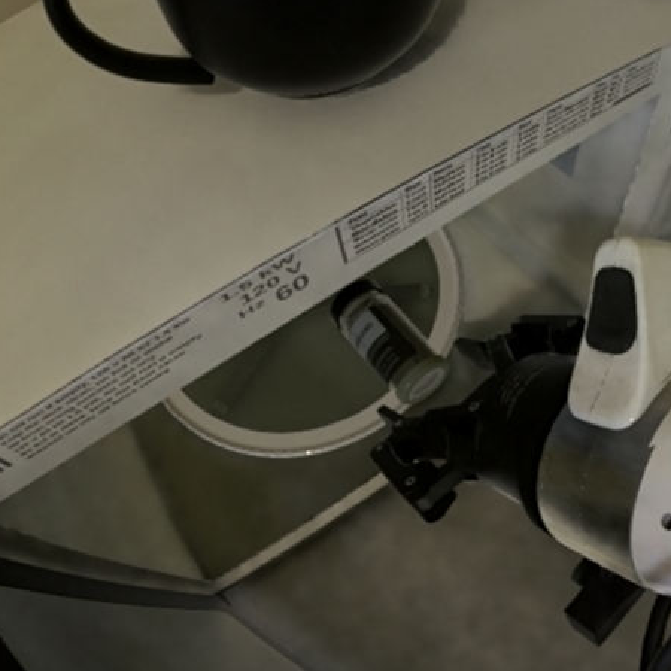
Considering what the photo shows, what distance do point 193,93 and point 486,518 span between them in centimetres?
34.8

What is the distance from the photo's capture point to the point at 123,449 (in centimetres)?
36.0

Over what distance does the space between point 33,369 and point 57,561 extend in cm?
12.4

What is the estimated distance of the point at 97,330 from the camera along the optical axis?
0.467 ft

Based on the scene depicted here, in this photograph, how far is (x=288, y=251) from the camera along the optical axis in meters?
0.146

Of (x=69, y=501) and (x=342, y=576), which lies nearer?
(x=69, y=501)

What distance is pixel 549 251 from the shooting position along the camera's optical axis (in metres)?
0.387

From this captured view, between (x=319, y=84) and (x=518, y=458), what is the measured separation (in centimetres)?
15.9

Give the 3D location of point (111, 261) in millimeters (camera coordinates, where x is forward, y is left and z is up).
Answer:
(154, 70, 20)

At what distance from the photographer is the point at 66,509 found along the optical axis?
0.230 meters

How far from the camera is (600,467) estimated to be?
15.0 cm

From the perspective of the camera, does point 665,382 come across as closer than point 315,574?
Yes

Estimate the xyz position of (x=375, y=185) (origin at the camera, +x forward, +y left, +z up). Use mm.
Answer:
(152, -11, 44)

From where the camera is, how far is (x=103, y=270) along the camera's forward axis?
153mm

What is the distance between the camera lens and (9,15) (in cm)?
39.7

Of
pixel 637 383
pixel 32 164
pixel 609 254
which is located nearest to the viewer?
pixel 637 383

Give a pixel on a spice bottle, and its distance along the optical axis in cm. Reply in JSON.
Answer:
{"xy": [370, 319], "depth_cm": 37.5}

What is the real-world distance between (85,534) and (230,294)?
16.8cm
